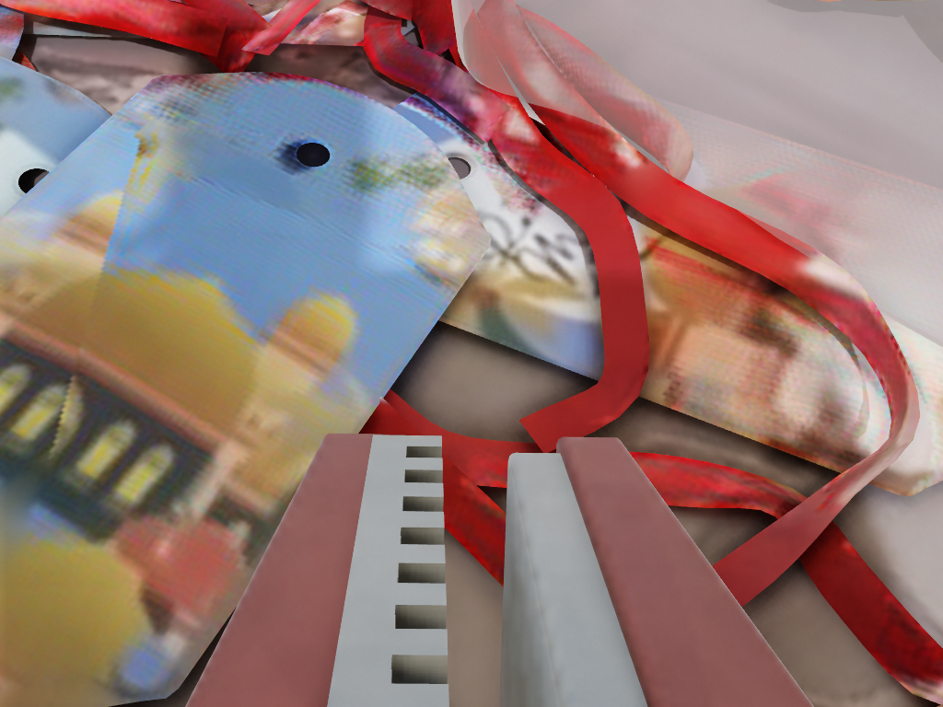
The up/down move of the end effector in its own frame that lines it up with the spot at pixel (x=39, y=86) is 3.0 centimeters up.
The lateral offset of the spot at pixel (x=385, y=396) from the gripper fingertips is 0.8 centimeters to the left.
The gap between the jaw tips and the spot at pixel (x=469, y=539) is about 6.8 centimeters.
